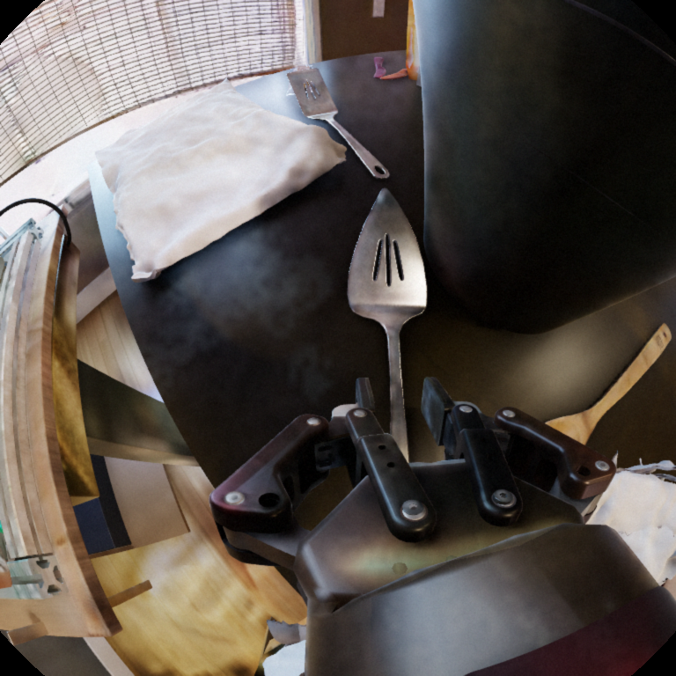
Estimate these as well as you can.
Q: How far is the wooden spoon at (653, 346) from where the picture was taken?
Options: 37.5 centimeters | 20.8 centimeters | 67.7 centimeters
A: 20.8 centimeters
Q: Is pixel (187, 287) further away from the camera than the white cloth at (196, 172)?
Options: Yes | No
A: No
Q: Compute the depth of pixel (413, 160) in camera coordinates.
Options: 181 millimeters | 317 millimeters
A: 317 millimeters
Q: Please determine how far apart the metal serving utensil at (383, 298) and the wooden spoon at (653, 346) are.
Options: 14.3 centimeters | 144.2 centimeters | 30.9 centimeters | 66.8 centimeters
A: 30.9 centimeters
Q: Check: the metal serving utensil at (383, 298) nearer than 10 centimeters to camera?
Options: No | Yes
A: No
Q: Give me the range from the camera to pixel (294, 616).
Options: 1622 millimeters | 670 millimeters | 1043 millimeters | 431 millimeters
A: 670 millimeters
